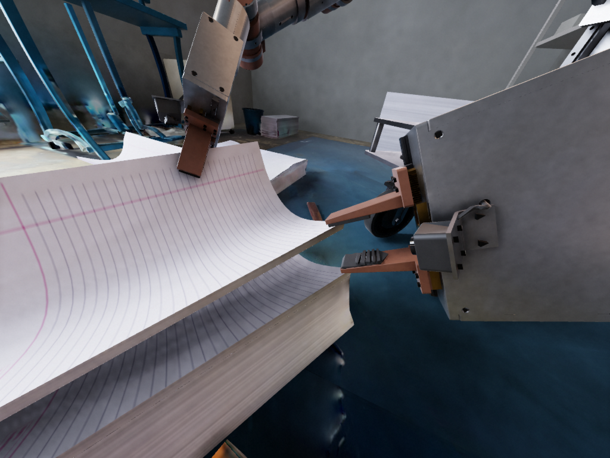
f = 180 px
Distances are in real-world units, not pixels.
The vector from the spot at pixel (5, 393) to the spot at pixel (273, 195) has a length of 276mm.
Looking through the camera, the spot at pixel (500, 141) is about 97mm away.
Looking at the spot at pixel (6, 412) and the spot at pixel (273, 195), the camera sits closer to the spot at pixel (6, 412).
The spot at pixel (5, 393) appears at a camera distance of 91mm.
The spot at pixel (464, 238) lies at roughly 114mm from the camera.
